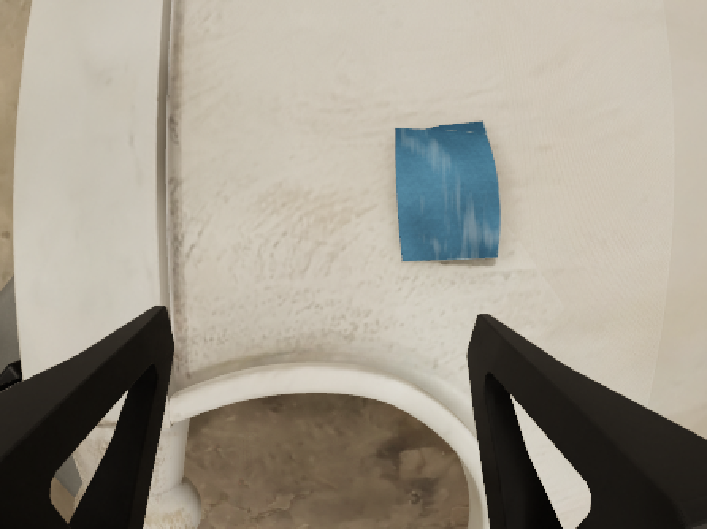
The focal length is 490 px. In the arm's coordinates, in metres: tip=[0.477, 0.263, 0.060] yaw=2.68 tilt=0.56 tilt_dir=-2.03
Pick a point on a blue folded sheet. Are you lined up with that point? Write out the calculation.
Blue folded sheet: pixel (444, 173)
Going straight down, the gripper lands at: (318, 287)
Offset right in the picture ≈ 0.064 m
Offset up in the picture ≈ 0.061 m
Picture right, in the arm's axes = (cos(yaw), sin(yaw)) = (cos(2.68), sin(2.68)) = (-0.895, 0.445)
Picture up, in the arm's axes = (-sin(yaw), cos(yaw)) = (-0.445, -0.895)
Move = offset right × picture right + offset up × picture up = 0.064 × (-0.895, 0.445) + 0.061 × (-0.445, -0.895) = (-0.084, -0.026) m
Goal = tip + move = (0.477, 0.263) + (-0.084, -0.026) = (0.393, 0.237) m
Distance to move = √((-0.084)² + (-0.026)²) = 0.088 m
Lined up (within 0.02 m)? 0.088 ≥ 0.02, so no
